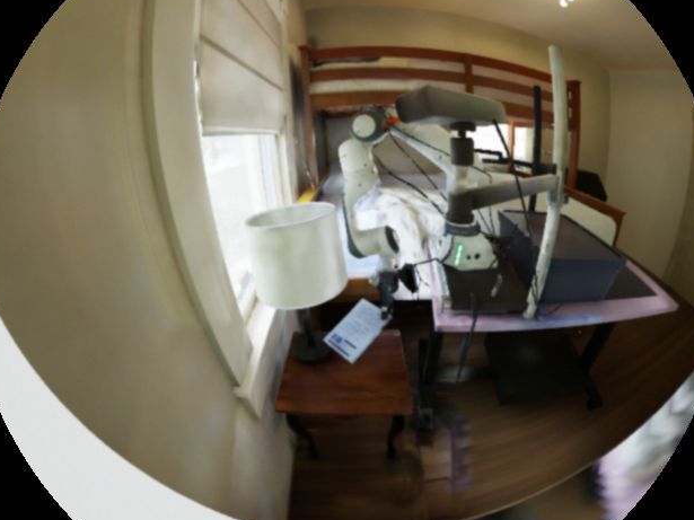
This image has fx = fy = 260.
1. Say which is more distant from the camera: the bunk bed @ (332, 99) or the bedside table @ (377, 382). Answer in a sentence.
Between the bunk bed @ (332, 99) and the bedside table @ (377, 382), the one lying at greater depth is the bunk bed.
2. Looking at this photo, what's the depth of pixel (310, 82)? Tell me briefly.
Pixel (310, 82) is at a depth of 1359 millimeters.
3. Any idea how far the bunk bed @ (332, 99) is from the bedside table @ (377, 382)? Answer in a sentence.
A straight line from the bunk bed @ (332, 99) to the bedside table @ (377, 382) would be 1492 millimeters long.
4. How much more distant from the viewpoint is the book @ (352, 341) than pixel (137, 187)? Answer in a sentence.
From the camera, the book @ (352, 341) is more distant than pixel (137, 187) by 494 millimeters.
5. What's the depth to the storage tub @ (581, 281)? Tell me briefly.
The depth of the storage tub @ (581, 281) is 609 millimeters.
